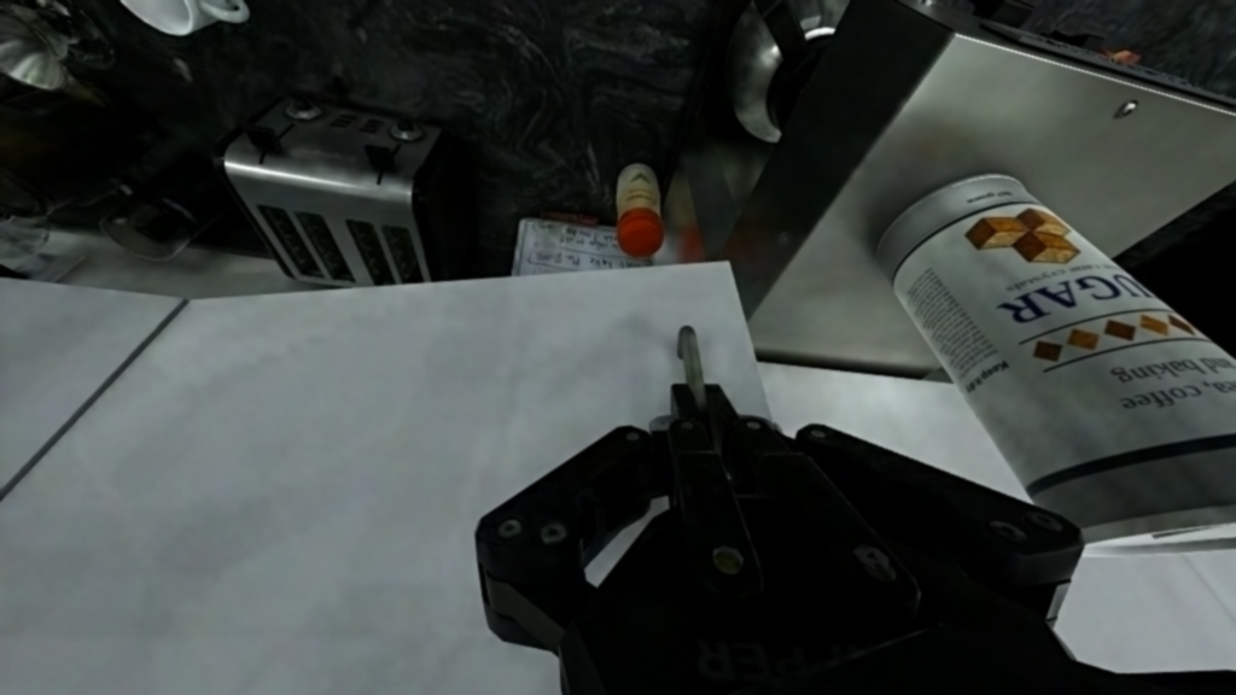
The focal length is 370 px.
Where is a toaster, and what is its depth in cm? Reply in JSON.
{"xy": [386, 176], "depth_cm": 50.6}
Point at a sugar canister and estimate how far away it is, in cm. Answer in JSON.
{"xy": [1121, 398], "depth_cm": 13.7}
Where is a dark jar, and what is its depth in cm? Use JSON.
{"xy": [186, 180], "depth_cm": 62.2}
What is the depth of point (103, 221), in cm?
55.0
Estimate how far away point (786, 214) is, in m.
0.28
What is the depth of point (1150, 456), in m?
0.13
